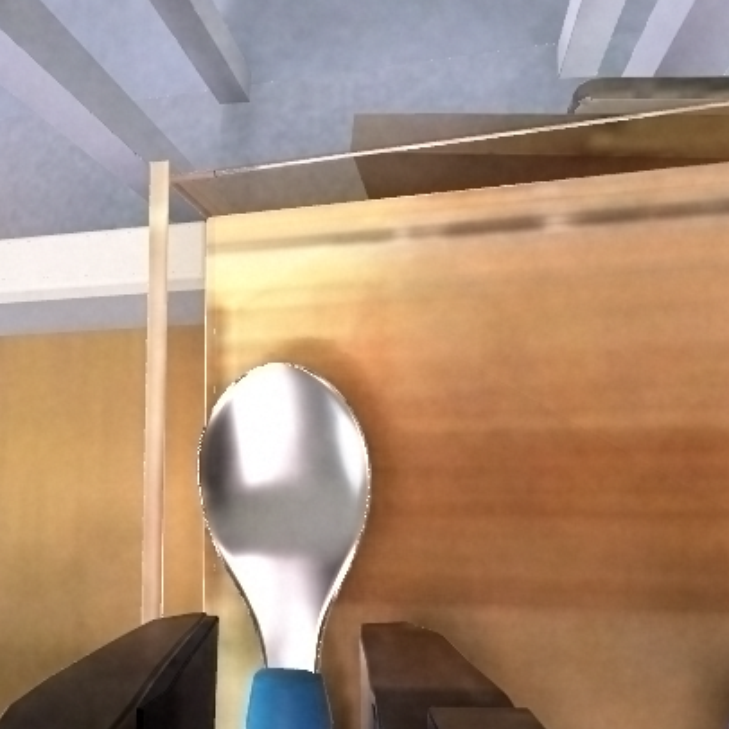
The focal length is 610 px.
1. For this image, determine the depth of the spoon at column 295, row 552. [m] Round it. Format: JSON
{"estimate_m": 0.11}
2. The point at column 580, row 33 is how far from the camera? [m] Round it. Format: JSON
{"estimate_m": 0.61}
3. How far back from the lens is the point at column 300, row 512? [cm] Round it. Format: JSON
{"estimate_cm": 11}
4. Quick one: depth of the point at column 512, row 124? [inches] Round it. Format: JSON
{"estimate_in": 5}
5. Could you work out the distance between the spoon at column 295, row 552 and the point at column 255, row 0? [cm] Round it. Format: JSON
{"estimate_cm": 82}
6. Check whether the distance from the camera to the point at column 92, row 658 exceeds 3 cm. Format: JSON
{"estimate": true}
